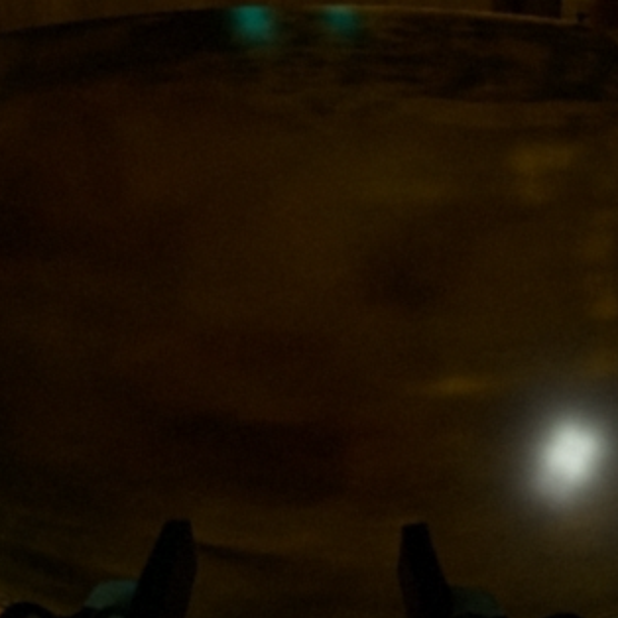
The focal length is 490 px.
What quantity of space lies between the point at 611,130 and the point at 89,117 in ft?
0.910

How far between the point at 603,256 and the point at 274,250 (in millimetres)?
157

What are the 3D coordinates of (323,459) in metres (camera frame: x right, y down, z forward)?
(0.006, 0.064, 0.204)

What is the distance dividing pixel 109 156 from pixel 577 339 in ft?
0.789

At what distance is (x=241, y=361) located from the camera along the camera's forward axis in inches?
8.23

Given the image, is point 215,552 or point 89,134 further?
point 89,134

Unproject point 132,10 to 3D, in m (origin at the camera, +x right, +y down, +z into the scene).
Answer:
(-0.148, -0.236, 0.329)

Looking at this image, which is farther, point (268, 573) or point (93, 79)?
point (93, 79)

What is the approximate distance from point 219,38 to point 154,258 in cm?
12.1

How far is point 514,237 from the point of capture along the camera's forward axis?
0.210 metres

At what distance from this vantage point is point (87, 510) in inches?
8.02

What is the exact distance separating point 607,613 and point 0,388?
0.319 meters

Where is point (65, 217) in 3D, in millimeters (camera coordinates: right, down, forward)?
(-119, -40, 218)

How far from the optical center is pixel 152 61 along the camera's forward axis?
0.740 feet

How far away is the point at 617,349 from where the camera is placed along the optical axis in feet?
0.666

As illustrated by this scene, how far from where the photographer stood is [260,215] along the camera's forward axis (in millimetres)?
215

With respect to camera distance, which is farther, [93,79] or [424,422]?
[93,79]

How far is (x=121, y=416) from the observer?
0.208 metres

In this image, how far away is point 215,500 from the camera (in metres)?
0.203

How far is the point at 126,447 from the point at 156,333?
0.178ft

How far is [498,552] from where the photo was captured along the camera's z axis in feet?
0.644
